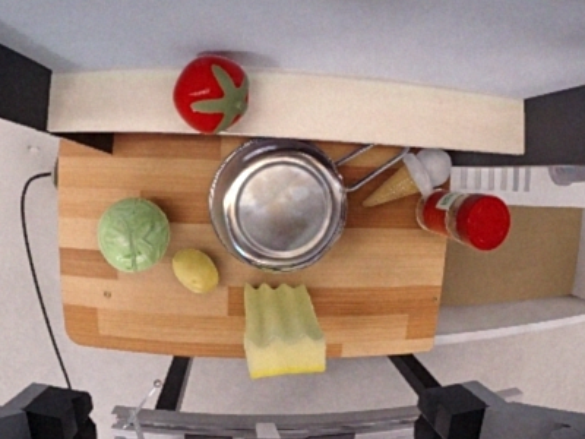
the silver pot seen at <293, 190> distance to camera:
31.8 centimetres
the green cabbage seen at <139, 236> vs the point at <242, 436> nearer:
The green cabbage seen at <139, 236>
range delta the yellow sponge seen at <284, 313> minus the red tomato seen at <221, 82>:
13.2 centimetres
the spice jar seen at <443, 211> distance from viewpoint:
32.8 centimetres
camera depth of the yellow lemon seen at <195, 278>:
33.4 centimetres
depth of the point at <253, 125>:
22.8 centimetres
